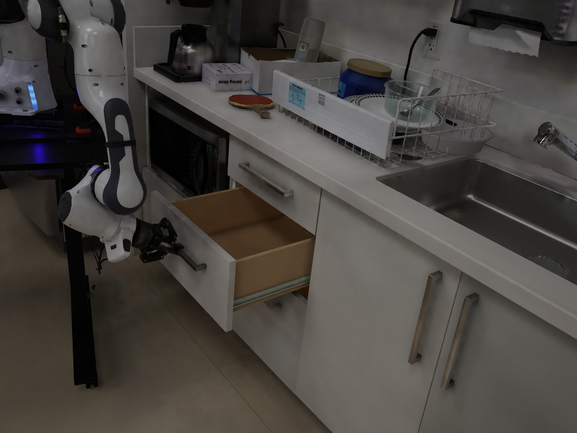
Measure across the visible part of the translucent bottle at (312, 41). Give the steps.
Actual span ≈ 8.3 cm
Edge pixels: (299, 38), (321, 44)
Span in pixels = √((321 - 299)² + (44 - 38)²) = 23 px
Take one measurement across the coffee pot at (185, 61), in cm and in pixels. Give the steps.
Actual span ≈ 17.8 cm
Edge pixels: (169, 48), (215, 52)
Span in pixels = √((215 - 169)² + (52 - 48)²) = 46 px
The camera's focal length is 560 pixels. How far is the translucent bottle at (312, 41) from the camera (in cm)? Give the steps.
Depth = focal length × actual span / span in pixels = 560 × 8.3 / 23 = 202.1 cm
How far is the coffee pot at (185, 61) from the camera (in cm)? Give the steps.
Depth = focal length × actual span / span in pixels = 560 × 17.8 / 46 = 216.7 cm
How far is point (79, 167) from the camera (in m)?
1.444
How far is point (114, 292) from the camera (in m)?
2.317
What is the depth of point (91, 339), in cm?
193.2
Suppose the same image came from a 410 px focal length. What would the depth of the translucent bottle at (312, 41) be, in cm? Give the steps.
Depth = focal length × actual span / span in pixels = 410 × 8.3 / 23 = 148.0 cm
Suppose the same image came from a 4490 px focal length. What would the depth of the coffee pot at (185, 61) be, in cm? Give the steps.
Depth = focal length × actual span / span in pixels = 4490 × 17.8 / 46 = 1737.4 cm
